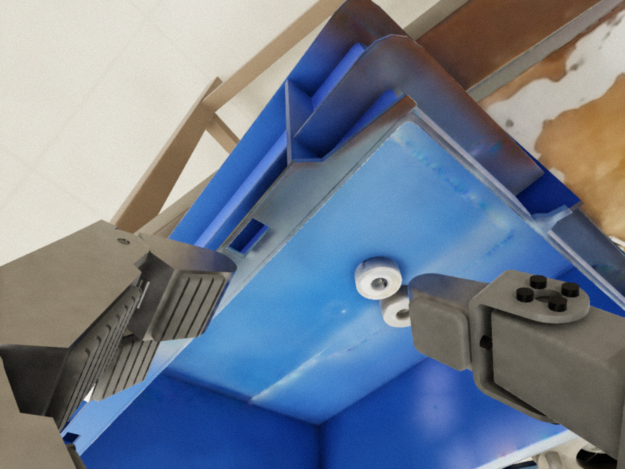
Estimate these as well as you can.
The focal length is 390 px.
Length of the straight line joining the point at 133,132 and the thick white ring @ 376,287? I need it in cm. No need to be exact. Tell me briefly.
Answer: Approximately 102 cm.
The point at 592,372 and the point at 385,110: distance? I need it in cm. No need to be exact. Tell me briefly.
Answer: Best guess: 9 cm.
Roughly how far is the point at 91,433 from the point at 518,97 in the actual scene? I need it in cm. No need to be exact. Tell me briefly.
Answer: My estimate is 35 cm.
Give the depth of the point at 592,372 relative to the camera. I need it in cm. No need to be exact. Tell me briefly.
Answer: The point at 592,372 sits about 8 cm away.
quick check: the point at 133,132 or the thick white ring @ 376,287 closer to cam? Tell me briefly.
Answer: It's the thick white ring @ 376,287.
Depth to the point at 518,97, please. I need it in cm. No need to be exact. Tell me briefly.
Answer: Maybe 25 cm.
